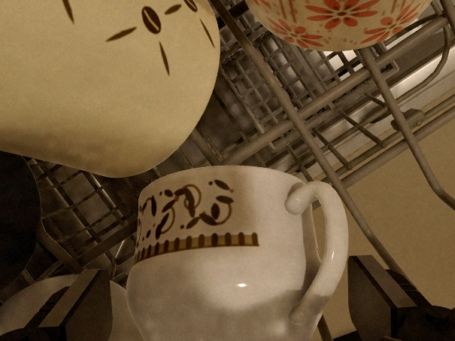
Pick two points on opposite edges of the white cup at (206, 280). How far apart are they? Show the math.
Physical size ≈ 6.3 cm
Edge pixels: (127, 277), (336, 287)
Size in pixels = √((336 − 127)² + (287 − 277)²) = 209 px
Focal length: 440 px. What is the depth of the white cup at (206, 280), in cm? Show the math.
Depth = focal length × physical size / size in pixels = 440 × 6.3 / 209 = 13.3 cm
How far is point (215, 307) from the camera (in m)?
0.12
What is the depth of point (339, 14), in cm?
13.5
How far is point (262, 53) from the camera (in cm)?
46.5
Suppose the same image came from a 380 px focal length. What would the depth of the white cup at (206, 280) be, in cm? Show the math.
Depth = focal length × physical size / size in pixels = 380 × 6.3 / 209 = 11.5 cm
